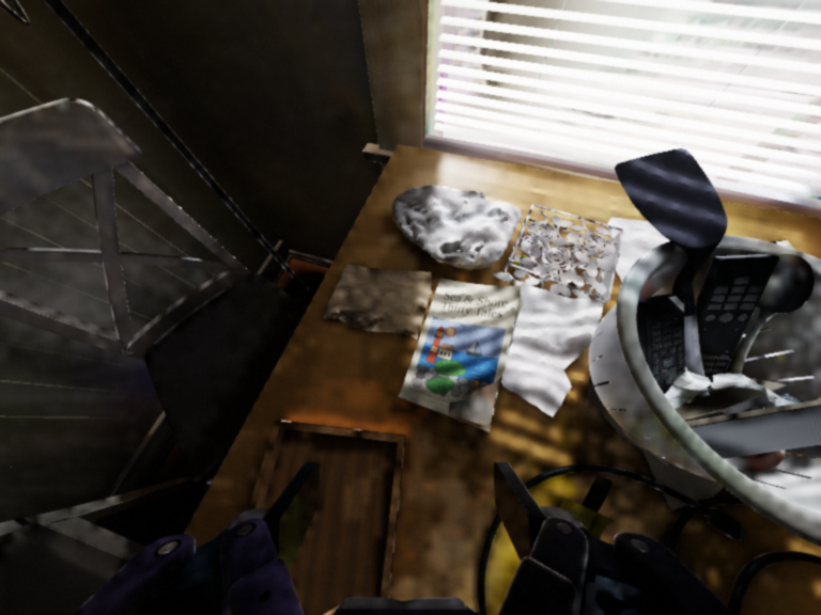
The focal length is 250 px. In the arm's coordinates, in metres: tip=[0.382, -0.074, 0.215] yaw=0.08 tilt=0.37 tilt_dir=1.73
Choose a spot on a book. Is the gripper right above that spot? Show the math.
Book: pixel (448, 367)
Where the gripper would land: (414, 440)
Offset right in the picture ≈ 0.048 m
Offset up in the picture ≈ 0.088 m
Picture right, in the arm's axes = (cos(yaw), sin(yaw)) = (cos(0.08), sin(0.08)) = (0.997, 0.080)
Picture up, in the arm's axes = (-sin(yaw), cos(yaw)) = (-0.080, 0.997)
Move = offset right × picture right + offset up × picture up = 0.048 × (0.997, 0.080) + 0.088 × (-0.080, 0.997) = (0.041, 0.092) m
New position = tip + move = (0.382, -0.074) + (0.041, 0.092) = (0.423, 0.018) m
Length of the move = √(0.041² + 0.092²) = 0.101 m
Lined up (within 0.02 m)? 0.101 ≥ 0.02, so no
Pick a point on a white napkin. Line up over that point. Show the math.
White napkin: pixel (538, 325)
Where the gripper would land: (414, 440)
Offset right in the picture ≈ 0.193 m
Offset up in the picture ≈ 0.156 m
Picture right, in the arm's axes = (cos(yaw), sin(yaw)) = (cos(0.08), sin(0.08)) = (0.997, 0.080)
Picture up, in the arm's axes = (-sin(yaw), cos(yaw)) = (-0.080, 0.997)
Move = offset right × picture right + offset up × picture up = 0.193 × (0.997, 0.080) + 0.156 × (-0.080, 0.997) = (0.180, 0.171) m
New position = tip + move = (0.382, -0.074) + (0.180, 0.171) = (0.562, 0.097) m
Length of the move = √(0.180² + 0.171²) = 0.248 m
Lined up to begin with (within 0.02 m)? 0.248 ≥ 0.02, so no
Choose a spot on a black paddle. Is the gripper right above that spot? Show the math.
Black paddle: pixel (696, 211)
Where the gripper would land: (414, 440)
Offset right in the picture ≈ 0.295 m
Offset up in the picture ≈ 0.217 m
Picture right, in the arm's axes = (cos(yaw), sin(yaw)) = (cos(0.08), sin(0.08)) = (0.997, 0.080)
Picture up, in the arm's axes = (-sin(yaw), cos(yaw)) = (-0.080, 0.997)
Move = offset right × picture right + offset up × picture up = 0.295 × (0.997, 0.080) + 0.217 × (-0.080, 0.997) = (0.277, 0.240) m
New position = tip + move = (0.382, -0.074) + (0.277, 0.240) = (0.659, 0.166) m
Length of the move = √(0.277² + 0.240²) = 0.367 m
Lined up (within 0.02 m)? 0.367 ≥ 0.02, so no
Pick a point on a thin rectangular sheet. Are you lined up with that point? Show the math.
Thin rectangular sheet: pixel (394, 304)
Where the gripper would land: (414, 440)
Offset right in the picture ≈ -0.029 m
Offset up in the picture ≈ 0.197 m
Picture right, in the arm's axes = (cos(yaw), sin(yaw)) = (cos(0.08), sin(0.08)) = (0.997, 0.080)
Picture up, in the arm's axes = (-sin(yaw), cos(yaw)) = (-0.080, 0.997)
Move = offset right × picture right + offset up × picture up = -0.029 × (0.997, 0.080) + 0.197 × (-0.080, 0.997) = (-0.045, 0.194) m
New position = tip + move = (0.382, -0.074) + (-0.045, 0.194) = (0.337, 0.120) m
Length of the move = √((-0.045)² + 0.194²) = 0.199 m
Lined up (within 0.02 m)? 0.199 ≥ 0.02, so no
